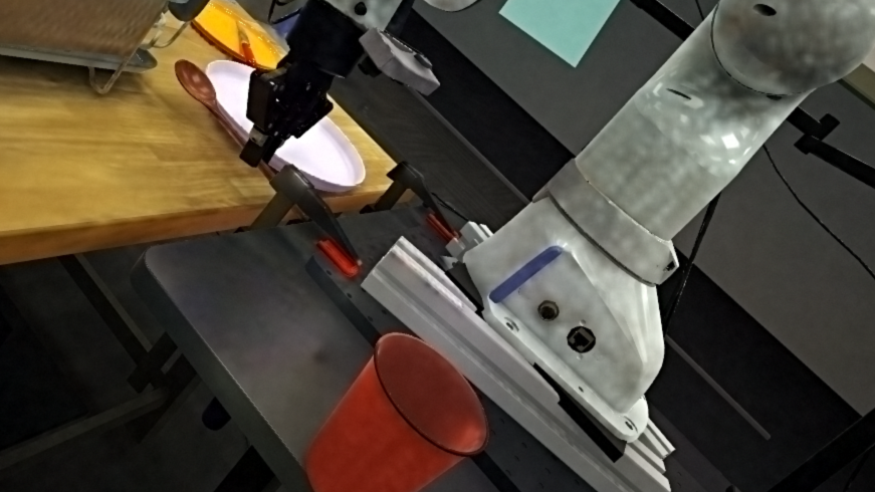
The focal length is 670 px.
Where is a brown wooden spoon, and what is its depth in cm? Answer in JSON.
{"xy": [182, 71], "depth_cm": 73.4}
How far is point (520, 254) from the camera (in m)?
0.584
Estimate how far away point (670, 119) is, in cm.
54.3
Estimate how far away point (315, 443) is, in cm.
38.1
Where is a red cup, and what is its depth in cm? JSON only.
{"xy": [356, 461], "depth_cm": 35.4}
